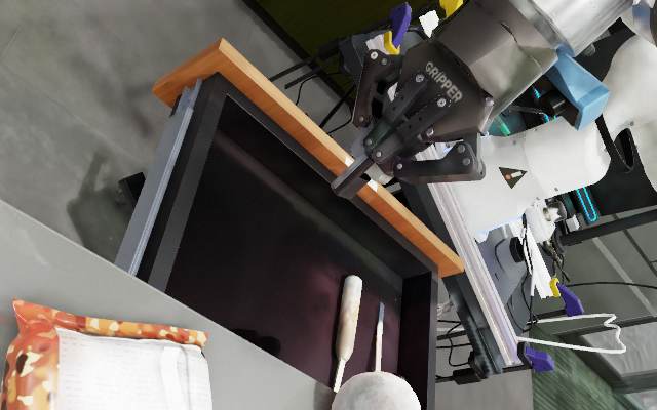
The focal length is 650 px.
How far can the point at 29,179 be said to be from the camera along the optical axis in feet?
4.668

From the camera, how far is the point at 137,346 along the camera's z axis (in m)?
0.410

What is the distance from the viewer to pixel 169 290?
63.1 centimetres

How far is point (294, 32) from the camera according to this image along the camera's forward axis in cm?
225.0

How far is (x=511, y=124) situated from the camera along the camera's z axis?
150.2 centimetres

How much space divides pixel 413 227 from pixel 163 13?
1332 mm

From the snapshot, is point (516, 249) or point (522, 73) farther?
point (516, 249)

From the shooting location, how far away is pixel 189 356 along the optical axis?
1.438 feet

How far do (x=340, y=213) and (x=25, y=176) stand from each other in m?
0.881

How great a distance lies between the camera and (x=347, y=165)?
81.1 centimetres

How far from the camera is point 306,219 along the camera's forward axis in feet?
2.741

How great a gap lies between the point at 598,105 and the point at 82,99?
4.582ft

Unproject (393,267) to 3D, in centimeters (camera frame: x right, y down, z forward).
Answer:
(9.6, 9.1, 95.3)

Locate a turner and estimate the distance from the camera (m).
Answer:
[348, 303], 0.820 m

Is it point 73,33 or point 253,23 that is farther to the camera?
point 253,23

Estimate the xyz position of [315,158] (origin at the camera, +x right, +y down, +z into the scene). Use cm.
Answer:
(-1.6, -5.8, 80.4)

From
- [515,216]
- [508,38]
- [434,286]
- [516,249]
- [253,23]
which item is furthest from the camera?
[253,23]

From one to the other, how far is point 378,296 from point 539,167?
304 millimetres

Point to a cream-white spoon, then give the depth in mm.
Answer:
(380, 344), 863 mm
